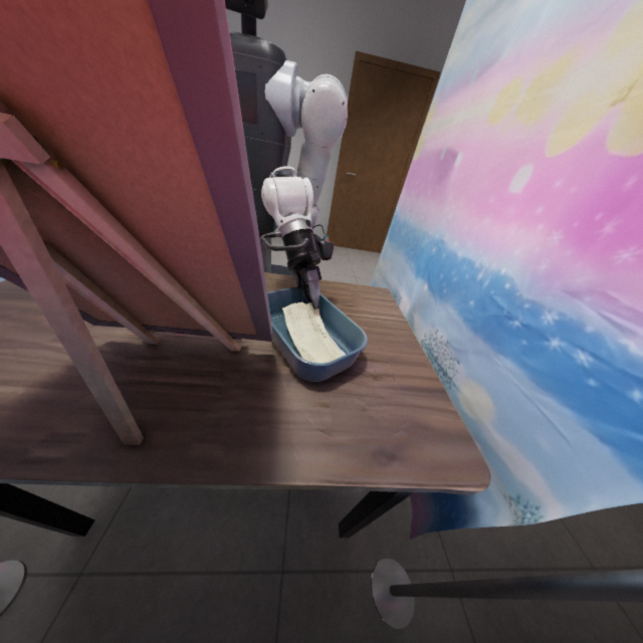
camera to the wooden easel stand at column 40, row 266 distance pls
In centimeters, please. Format: JSON
=> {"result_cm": 14.9}
Camera distance of the spot at pixel column 97, row 557? In centimeters, please. Format: JSON
=> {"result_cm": 64.9}
Determine whether the spot at pixel column 623, row 536 or the spot at pixel column 105, row 230 is closer to the camera. Format: JSON
=> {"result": "spot at pixel column 105, row 230"}
depth of the spot at pixel column 283, row 86
In centimeters, please. Format: JSON
=> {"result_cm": 47.0}
How far apart, point to point, are the spot at pixel column 623, row 536 and the wooden easel stand at column 40, row 266? In centimeters, please. Format: JSON
=> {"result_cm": 195.0}
